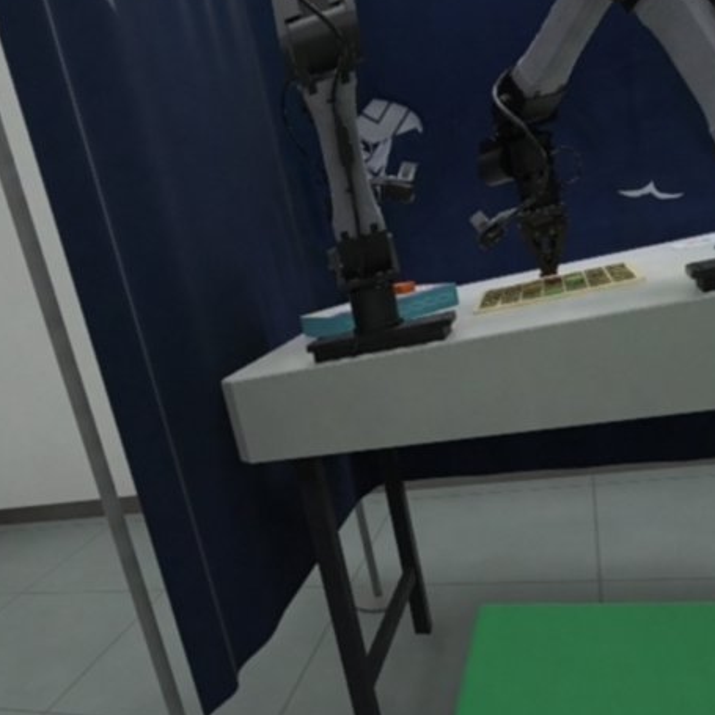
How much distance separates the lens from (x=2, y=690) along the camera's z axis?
5.355 feet

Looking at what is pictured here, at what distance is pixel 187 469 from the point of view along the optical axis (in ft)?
3.222

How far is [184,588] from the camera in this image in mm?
908

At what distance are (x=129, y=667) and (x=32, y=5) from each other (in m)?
1.471

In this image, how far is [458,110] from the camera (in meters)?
1.503

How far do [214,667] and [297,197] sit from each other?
3.213 feet

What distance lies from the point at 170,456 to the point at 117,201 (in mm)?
340

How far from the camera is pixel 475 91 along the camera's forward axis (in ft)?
4.881

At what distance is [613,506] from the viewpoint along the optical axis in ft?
7.050

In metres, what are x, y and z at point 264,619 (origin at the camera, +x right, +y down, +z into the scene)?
(-0.154, 0.422, 1.096)

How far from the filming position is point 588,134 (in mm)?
1459

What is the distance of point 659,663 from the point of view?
712mm

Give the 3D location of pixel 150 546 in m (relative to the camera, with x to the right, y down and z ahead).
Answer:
(-0.774, 0.696, 2.472)

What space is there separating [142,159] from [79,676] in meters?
1.340

